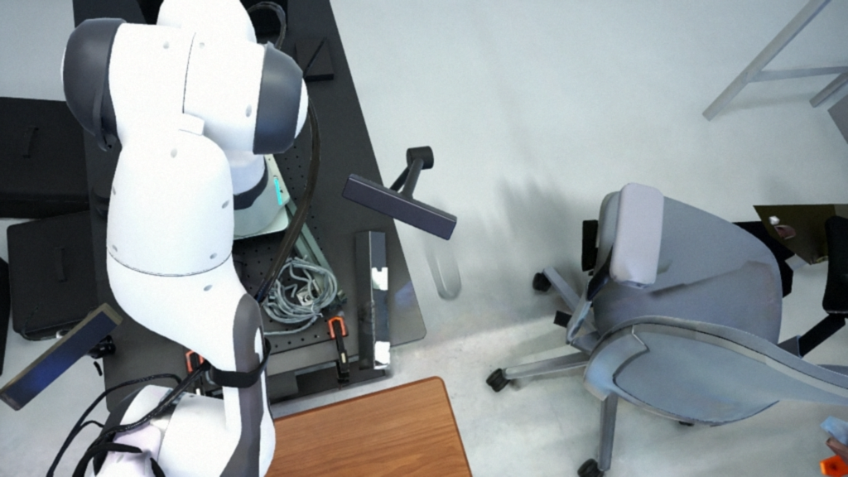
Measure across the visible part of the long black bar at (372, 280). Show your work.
Actual size ~ 28.9 cm
Opposite edges: (371, 231), (374, 369)
Apparent size = sqrt((374 - 371)**2 + (369 - 231)**2) = 138 px
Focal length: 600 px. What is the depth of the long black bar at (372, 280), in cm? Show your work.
Depth = focal length * actual size / apparent size = 600 * 28.9 / 138 = 125.7 cm
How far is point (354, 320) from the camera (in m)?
1.197
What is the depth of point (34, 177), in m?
1.748
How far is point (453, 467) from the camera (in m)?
1.069
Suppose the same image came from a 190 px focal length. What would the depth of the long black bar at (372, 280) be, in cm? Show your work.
Depth = focal length * actual size / apparent size = 190 * 28.9 / 138 = 39.8 cm
